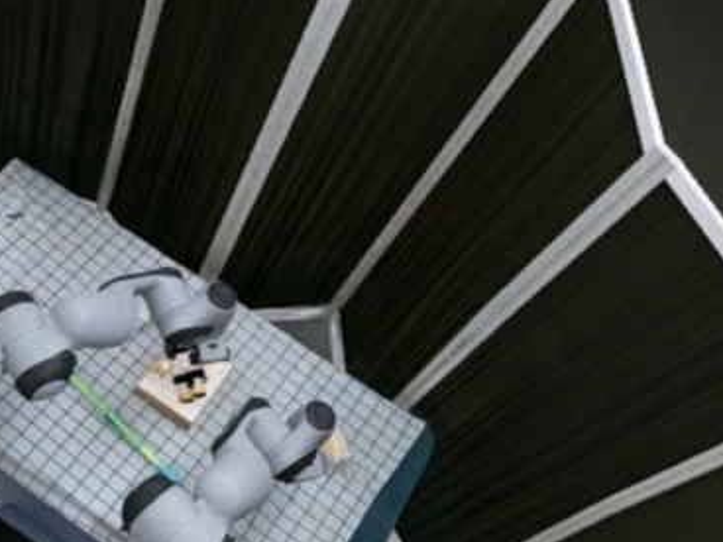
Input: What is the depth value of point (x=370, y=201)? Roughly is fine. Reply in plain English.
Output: Point (x=370, y=201) sits about 277 cm away.
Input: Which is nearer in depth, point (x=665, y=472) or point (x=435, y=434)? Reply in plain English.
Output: The closer one is point (x=665, y=472).
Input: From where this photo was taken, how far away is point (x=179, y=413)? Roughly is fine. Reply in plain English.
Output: It's about 234 cm away.
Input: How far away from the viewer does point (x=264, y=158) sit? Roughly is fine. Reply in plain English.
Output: Somewhere near 241 cm.
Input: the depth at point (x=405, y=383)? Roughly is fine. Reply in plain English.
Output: 277 cm or so.
